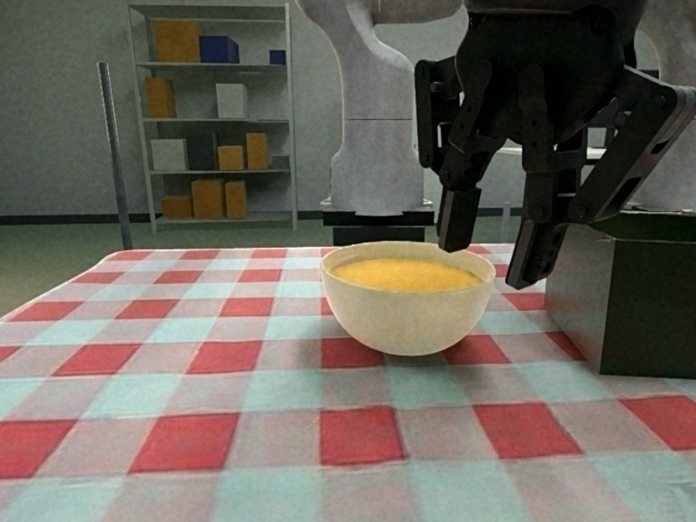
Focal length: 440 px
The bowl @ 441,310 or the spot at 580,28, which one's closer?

the spot at 580,28

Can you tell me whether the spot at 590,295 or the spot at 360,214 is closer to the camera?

the spot at 590,295

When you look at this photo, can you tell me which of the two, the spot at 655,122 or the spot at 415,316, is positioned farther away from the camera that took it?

the spot at 415,316

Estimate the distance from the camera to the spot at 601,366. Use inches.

10.2 in

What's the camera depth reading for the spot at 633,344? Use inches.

9.9 in

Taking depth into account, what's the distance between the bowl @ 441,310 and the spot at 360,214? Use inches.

16.9 in

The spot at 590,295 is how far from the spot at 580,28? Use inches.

6.4 in

